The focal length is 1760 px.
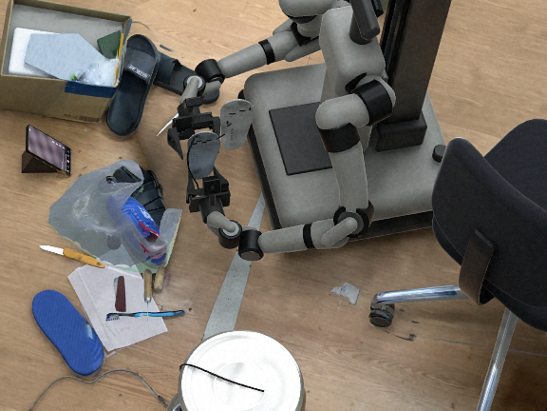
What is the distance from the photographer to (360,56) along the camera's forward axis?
412.3 cm

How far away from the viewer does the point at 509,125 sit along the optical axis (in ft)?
15.76

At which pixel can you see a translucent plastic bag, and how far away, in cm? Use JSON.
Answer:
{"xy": [97, 215], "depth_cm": 451.6}

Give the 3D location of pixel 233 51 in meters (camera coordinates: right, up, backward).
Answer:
(-0.112, 0.424, -4.858)

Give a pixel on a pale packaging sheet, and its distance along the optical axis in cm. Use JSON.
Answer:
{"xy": [38, 47], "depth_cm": 457.0}

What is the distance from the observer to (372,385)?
4.38 metres

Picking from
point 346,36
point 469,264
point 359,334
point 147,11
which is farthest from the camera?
point 147,11

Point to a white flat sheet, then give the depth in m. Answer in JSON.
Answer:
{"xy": [96, 292], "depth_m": 4.450}

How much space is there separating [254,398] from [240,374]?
6.4 cm

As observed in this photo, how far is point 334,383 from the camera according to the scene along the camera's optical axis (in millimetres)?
4377

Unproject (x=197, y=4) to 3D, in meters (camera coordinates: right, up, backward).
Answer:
(-0.214, 0.563, -4.930)

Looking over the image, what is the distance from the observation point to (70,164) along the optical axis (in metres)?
4.63

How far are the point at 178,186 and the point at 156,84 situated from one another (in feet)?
1.05

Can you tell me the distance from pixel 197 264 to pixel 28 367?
51.3 centimetres

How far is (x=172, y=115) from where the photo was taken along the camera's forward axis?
4.74 m

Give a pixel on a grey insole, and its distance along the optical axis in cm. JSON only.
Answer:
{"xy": [234, 114], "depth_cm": 423.6}

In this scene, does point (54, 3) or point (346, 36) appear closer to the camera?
point (346, 36)

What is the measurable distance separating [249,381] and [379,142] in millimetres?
864

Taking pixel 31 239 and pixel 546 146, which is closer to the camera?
pixel 546 146

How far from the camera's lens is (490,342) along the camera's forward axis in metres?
4.47

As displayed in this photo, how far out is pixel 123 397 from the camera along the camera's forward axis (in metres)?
4.32
